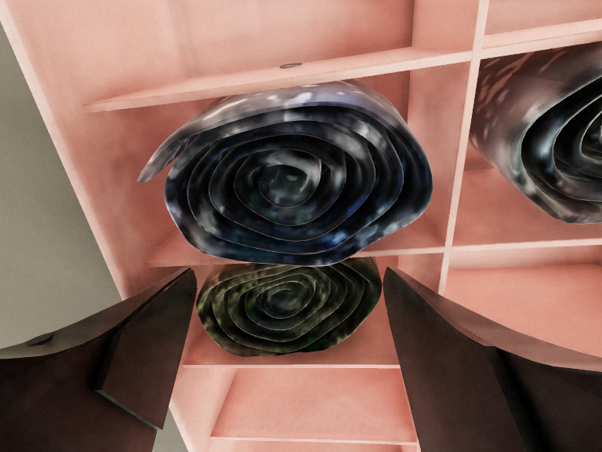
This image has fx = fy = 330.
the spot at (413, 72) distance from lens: 5.9 inches.
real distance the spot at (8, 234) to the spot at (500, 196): 11.6 inches.
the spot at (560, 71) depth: 3.5 inches.
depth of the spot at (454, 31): 3.9 inches.
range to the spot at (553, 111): 3.6 inches.
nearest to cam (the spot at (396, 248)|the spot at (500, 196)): The spot at (396, 248).
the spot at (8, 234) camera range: 8.5 inches.
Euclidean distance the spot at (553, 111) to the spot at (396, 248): 2.2 inches.
